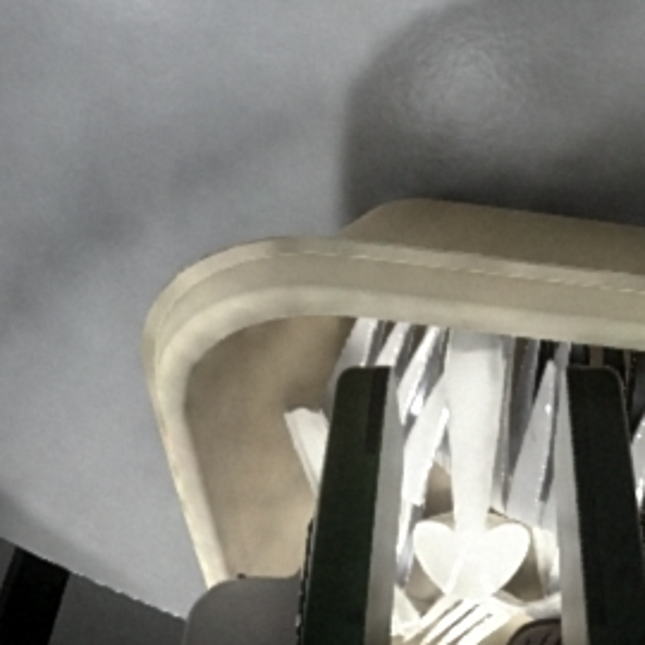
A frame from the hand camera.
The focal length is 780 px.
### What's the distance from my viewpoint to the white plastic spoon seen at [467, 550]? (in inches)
8.3 inches.

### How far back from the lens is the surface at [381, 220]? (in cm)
11.5 centimeters.

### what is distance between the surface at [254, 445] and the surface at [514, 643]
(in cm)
11.9 centimeters.

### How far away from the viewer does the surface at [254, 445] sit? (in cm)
13.2 centimeters.

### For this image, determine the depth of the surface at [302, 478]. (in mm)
160 millimeters.

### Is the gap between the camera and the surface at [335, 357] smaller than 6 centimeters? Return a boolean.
False

